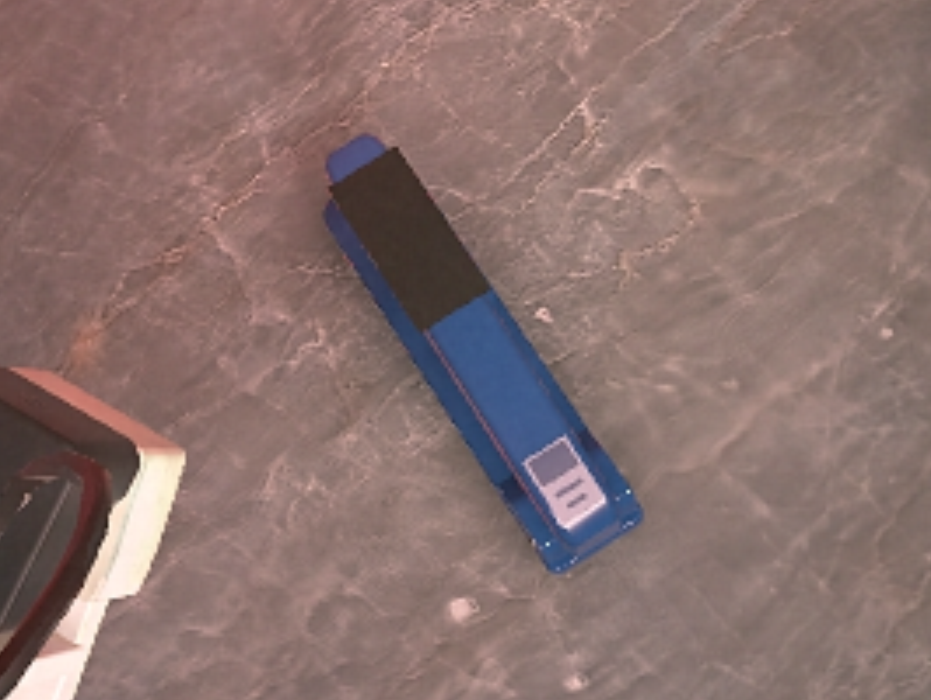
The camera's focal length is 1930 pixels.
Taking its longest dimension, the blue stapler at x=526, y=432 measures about 6.1 inches.
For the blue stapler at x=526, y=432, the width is 1.4 inches.
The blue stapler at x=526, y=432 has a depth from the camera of 24.2 inches.
